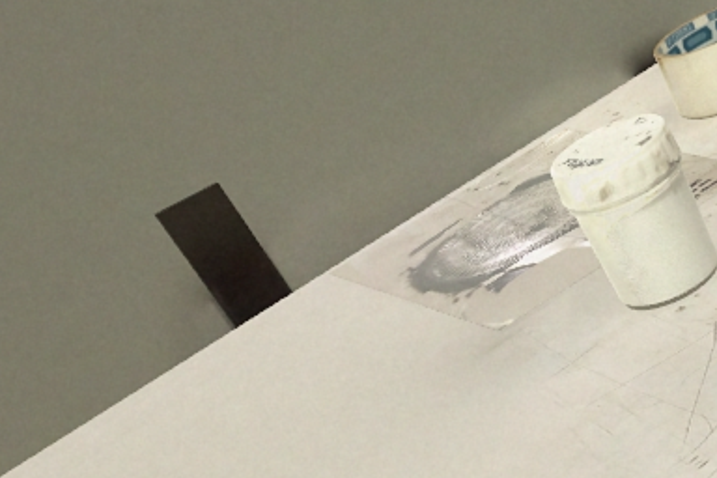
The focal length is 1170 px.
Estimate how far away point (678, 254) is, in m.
0.617
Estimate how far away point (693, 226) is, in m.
0.620
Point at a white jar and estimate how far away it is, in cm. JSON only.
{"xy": [652, 236], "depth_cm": 61.1}
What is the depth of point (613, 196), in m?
0.601
